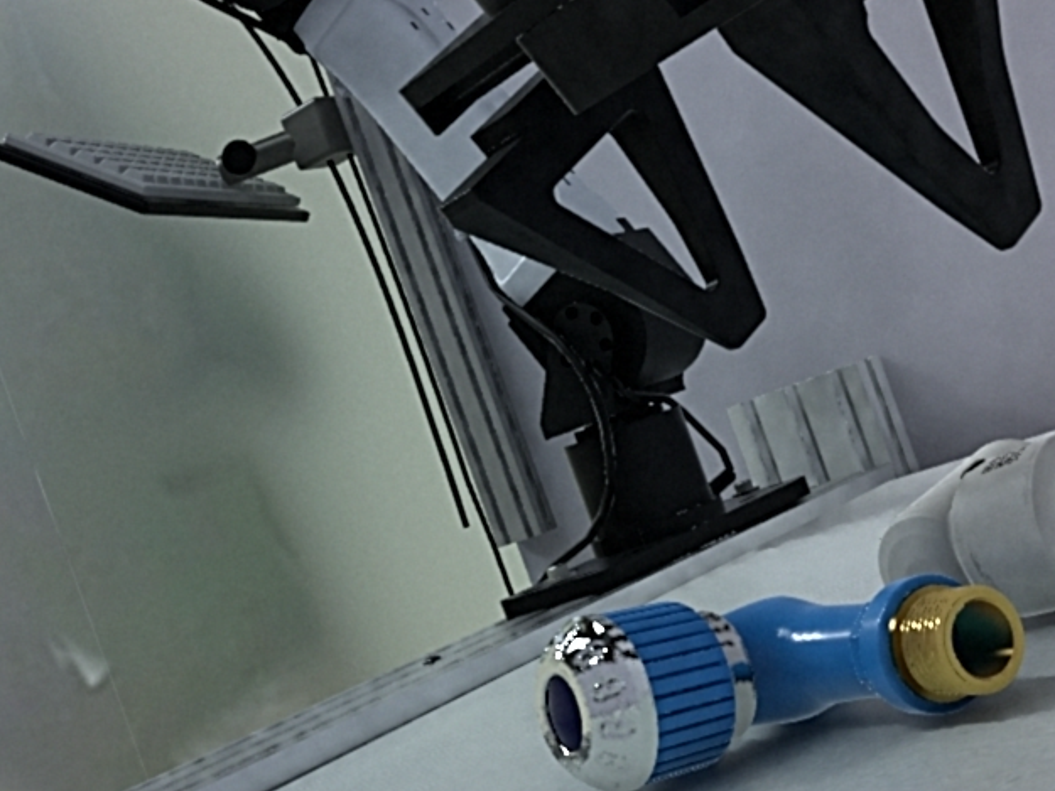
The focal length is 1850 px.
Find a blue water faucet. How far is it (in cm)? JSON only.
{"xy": [625, 699], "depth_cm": 37.9}
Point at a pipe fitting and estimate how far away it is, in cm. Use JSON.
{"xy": [1027, 495], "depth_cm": 41.4}
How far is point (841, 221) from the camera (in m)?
1.046
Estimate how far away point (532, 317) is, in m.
0.892
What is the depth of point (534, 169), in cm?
42.8
